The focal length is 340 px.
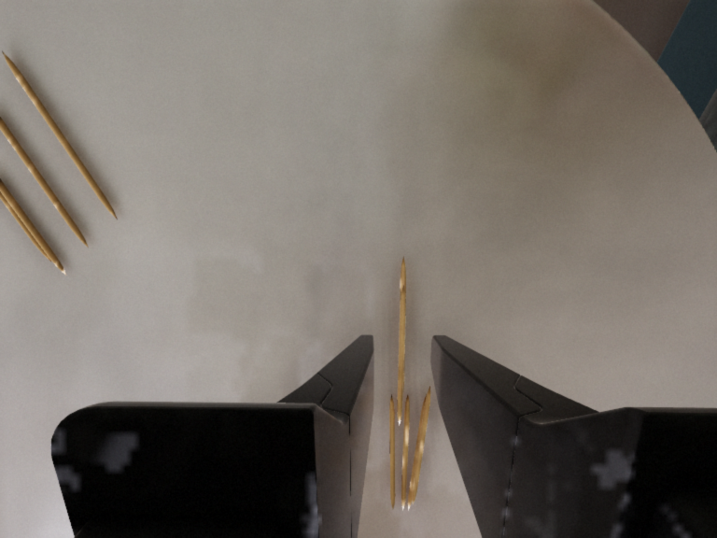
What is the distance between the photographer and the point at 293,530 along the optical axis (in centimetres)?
3.9

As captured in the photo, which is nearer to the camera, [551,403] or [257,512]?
[257,512]

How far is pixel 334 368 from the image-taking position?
78 millimetres

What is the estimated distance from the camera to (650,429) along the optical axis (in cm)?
3.4

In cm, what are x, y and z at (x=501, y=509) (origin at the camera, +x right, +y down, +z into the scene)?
(2.6, 4.4, 6.3)

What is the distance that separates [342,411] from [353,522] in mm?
26

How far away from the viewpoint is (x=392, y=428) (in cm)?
14.7

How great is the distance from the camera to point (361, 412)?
2.84 inches

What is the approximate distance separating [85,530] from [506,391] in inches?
2.56

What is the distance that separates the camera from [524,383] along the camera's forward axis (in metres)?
0.069

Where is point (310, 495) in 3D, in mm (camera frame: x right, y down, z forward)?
(-5, 25, 38)

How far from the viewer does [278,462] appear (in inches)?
1.44

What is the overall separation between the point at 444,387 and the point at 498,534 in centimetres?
3.3

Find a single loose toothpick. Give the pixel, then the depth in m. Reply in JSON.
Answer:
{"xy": [27, 90], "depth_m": 0.115}

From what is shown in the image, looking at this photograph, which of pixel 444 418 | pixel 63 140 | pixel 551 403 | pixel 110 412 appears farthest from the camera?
pixel 63 140

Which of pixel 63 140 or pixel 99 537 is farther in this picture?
pixel 63 140

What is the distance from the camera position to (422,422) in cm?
14.4
